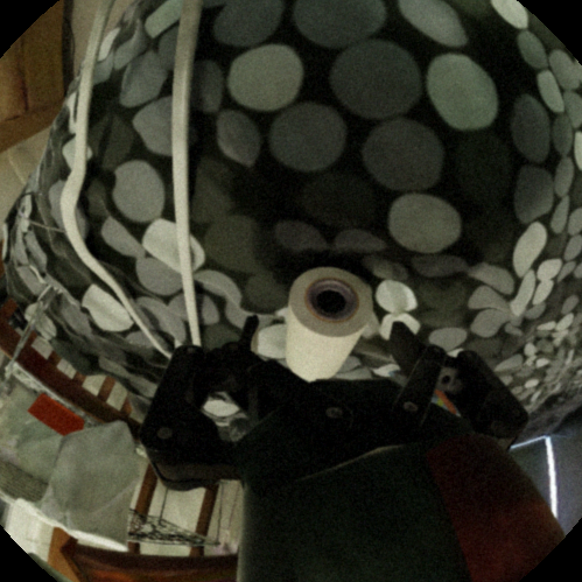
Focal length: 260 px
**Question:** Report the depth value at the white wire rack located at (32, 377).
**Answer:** 21.3 centimetres.

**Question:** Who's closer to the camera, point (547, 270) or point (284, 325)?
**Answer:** Going with point (547, 270).

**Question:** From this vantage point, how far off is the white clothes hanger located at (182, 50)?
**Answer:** 8.0 centimetres or so.

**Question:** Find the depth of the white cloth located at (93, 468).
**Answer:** The white cloth located at (93, 468) sits about 22.7 centimetres away.

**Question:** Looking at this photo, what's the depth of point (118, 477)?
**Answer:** 26.0 centimetres.

